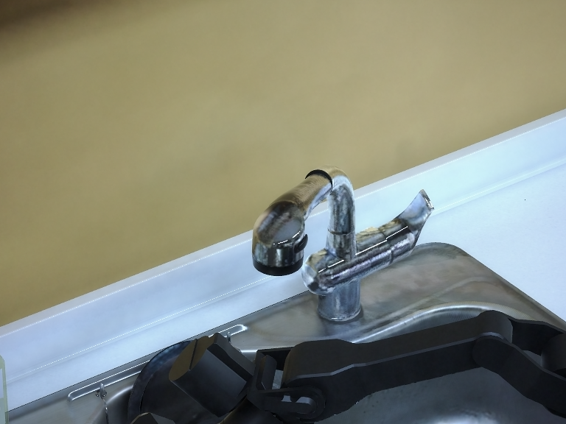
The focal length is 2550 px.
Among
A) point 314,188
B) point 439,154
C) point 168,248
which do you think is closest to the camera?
point 314,188

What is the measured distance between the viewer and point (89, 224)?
2.85 meters

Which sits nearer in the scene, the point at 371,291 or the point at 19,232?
the point at 19,232

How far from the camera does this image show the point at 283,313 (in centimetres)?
297.0

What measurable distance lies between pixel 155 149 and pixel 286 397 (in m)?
0.50

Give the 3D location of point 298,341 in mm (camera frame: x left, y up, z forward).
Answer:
(-18, -149, 2930)

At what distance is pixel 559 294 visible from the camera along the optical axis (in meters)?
2.98

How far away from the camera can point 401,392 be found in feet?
9.88

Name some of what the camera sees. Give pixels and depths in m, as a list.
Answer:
- silver faucet (329, 270): 2.905 m

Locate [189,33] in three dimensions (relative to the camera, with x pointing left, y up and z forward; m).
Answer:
(0.104, 0.198, 2.817)

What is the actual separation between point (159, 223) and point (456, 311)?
367 mm

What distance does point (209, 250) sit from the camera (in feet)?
9.73

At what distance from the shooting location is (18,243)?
280.5 centimetres

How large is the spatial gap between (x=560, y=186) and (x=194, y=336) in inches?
21.66

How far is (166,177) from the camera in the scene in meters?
2.89

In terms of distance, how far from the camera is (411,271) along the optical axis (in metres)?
3.04

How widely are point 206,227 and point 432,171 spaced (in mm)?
322

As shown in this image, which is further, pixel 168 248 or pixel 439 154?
pixel 439 154
